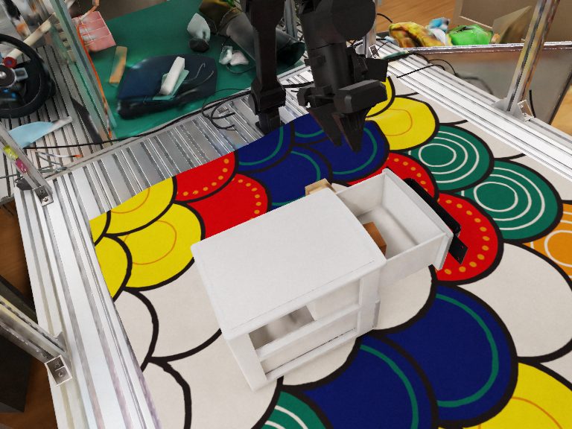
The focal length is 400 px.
nearer item, the white elongated block at x=165, y=87 vs the white drawer cabinet at x=312, y=254: the white drawer cabinet
the steering wheel at x=25, y=77 depth: 1256 millimetres
camera range to the spot at x=117, y=183: 1009 millimetres
depth at the spot at x=354, y=363: 650 millimetres
the spot at x=232, y=410-to-spot at x=33, y=23 depth gap: 1246 millimetres
the spot at x=129, y=106 z-depth: 1302 millimetres
